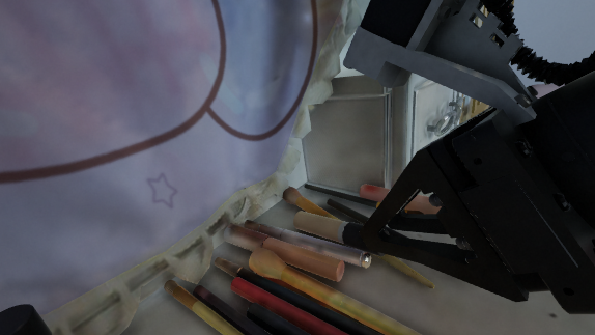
[INFO] the thin yellow handled brush at <202, 312> z-depth: 170 mm.
[INFO] camera range to the large yellow handled brush at <257, 262>: 192 mm.
[INFO] point <41, 38> observed depth: 110 mm.
[INFO] point <160, 271> to point <392, 34> depth separation: 41 mm.
[INFO] point <530, 260> distance to camera: 87 mm.
[INFO] point <337, 274> depth: 181 mm.
[INFO] distance between the large yellow handled brush at <257, 262> and the thin yellow handled brush at <202, 312>: 46 mm.
